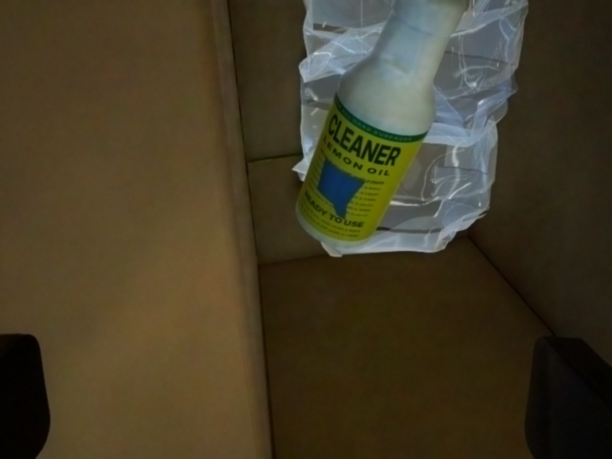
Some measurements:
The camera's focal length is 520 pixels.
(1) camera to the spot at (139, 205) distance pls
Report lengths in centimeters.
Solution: about 14.4 centimeters
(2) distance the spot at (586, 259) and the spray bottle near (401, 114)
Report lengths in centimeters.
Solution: about 14.3 centimeters
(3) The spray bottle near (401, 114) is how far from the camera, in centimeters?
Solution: about 31.0 centimeters
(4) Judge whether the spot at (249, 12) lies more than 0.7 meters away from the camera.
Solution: no
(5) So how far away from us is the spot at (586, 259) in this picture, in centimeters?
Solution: about 31.5 centimeters
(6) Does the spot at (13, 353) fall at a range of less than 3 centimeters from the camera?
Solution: no
